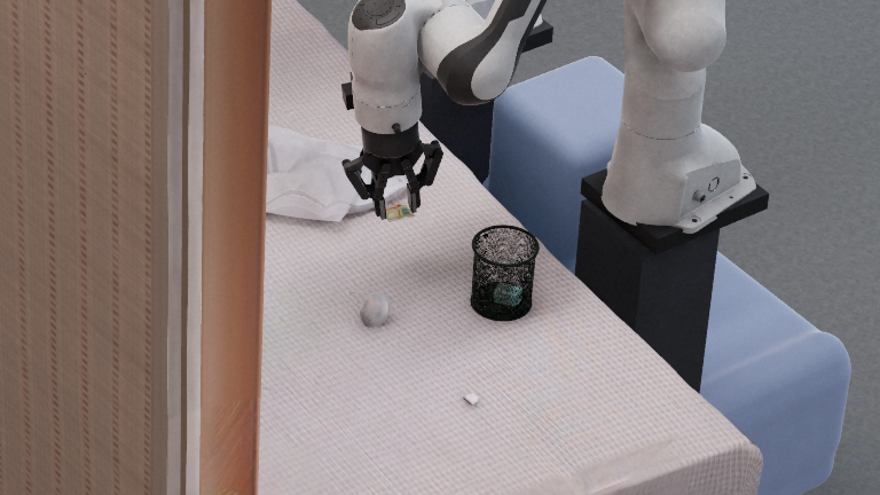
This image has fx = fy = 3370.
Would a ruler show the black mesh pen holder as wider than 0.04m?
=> yes
